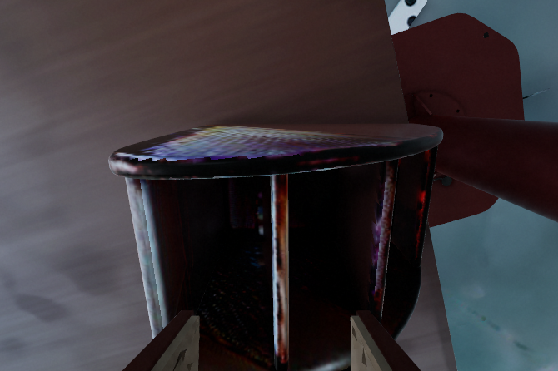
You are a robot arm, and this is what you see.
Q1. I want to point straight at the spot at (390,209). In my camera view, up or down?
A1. up

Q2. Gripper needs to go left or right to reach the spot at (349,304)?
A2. right

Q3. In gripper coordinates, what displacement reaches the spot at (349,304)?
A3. right 0.039 m, then down 0.018 m, then forward 0.075 m

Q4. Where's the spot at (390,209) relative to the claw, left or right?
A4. right

